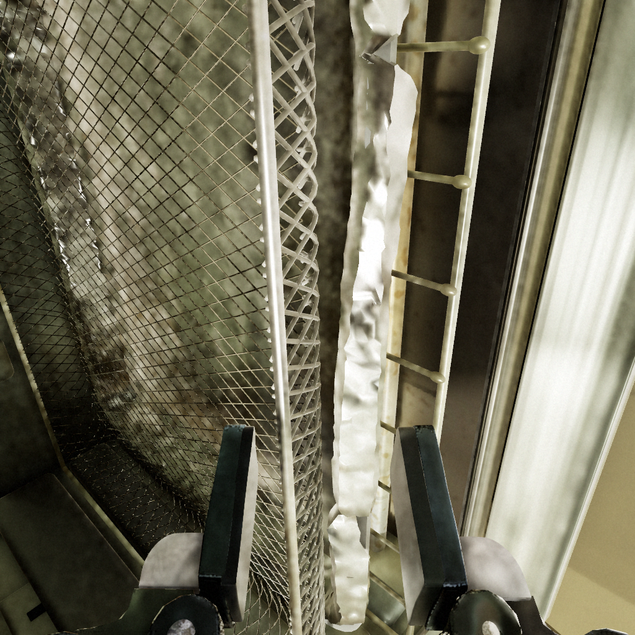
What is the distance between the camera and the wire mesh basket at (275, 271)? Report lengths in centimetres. 9 cm
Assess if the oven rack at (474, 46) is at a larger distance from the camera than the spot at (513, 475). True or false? false
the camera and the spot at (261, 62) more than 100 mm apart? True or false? false
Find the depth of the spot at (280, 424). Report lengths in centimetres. 11 cm
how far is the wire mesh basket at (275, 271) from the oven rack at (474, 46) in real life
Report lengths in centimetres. 7 cm
